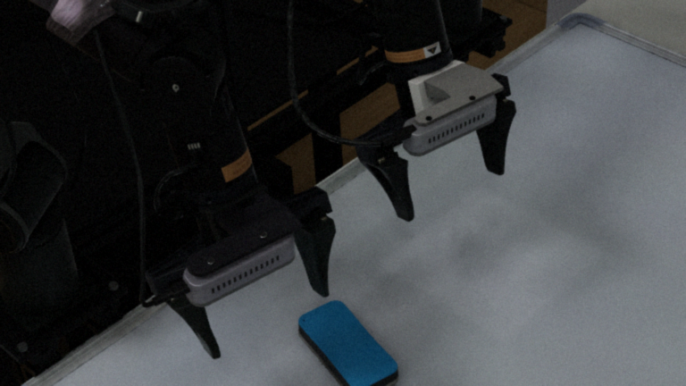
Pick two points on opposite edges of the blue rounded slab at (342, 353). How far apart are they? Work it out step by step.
True size: about 5.1 cm
Opposite edges: (326, 368), (367, 332)
Size in pixels = sqrt((367 - 326)^2 + (368 - 332)^2) = 55 px
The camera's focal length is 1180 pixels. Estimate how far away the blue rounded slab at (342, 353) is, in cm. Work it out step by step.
Distance from the camera = focal length * true size / size in pixels = 1180 * 5.1 / 55 = 109.4 cm
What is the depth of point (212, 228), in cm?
92.8
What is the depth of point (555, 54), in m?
1.455
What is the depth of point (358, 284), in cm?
116.8
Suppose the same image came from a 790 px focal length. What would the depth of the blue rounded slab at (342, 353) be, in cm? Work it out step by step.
Distance from the camera = focal length * true size / size in pixels = 790 * 5.1 / 55 = 73.3 cm
